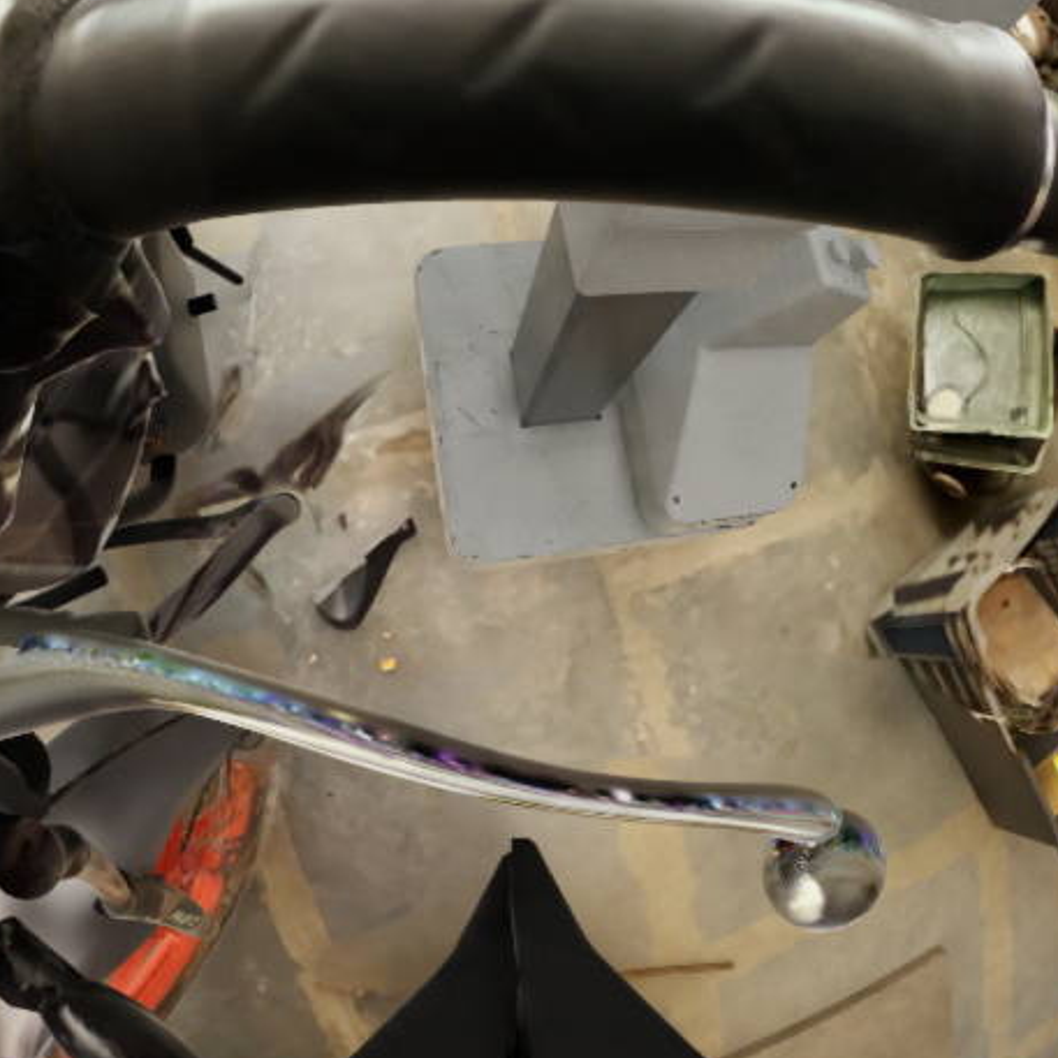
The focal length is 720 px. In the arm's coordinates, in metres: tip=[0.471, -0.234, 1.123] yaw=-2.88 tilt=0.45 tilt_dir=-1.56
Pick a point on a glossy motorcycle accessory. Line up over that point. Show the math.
Glossy motorcycle accessory: at (144, 1054)
Going straight down, the gripper lands at: (440, 644)
Gap right in the picture ≈ -0.158 m
Gap up in the picture ≈ -0.182 m
Picture right, in the arm's axes = (cos(yaw), sin(yaw)) = (cos(-2.88), sin(-2.88)) = (-0.966, -0.259)
Picture up, in the arm's axes = (-sin(yaw), cos(yaw)) = (0.259, -0.966)
Move = gap right · picture right + gap up · picture up = -0.158 · (-0.966, -0.259) + (-0.182) · (0.259, -0.966) = (0.105, 0.217) m
Goal = tip + move = (0.471, -0.234) + (0.105, 0.217) = (0.576, -0.017) m
Length of the move = √(0.105² + 0.217²) = 0.241 m
Already lined up (within 0.02 m)? 0.241 ≥ 0.02, so no
